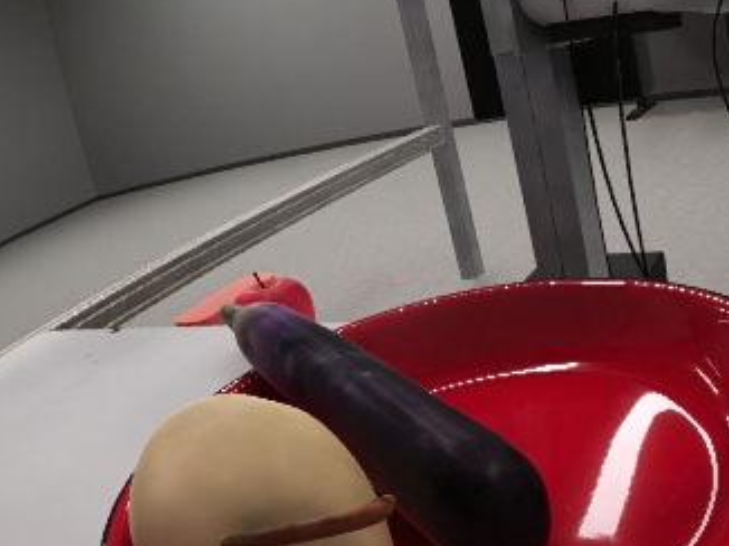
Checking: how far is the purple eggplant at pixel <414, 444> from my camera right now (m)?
0.206 m
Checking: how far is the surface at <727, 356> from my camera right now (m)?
0.248 m
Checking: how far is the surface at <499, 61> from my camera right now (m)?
0.957 m
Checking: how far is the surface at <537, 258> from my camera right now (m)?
1.037 m
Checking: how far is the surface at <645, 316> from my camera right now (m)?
0.295 m
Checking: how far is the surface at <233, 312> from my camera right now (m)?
0.338 m
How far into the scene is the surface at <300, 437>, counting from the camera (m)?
0.205 m
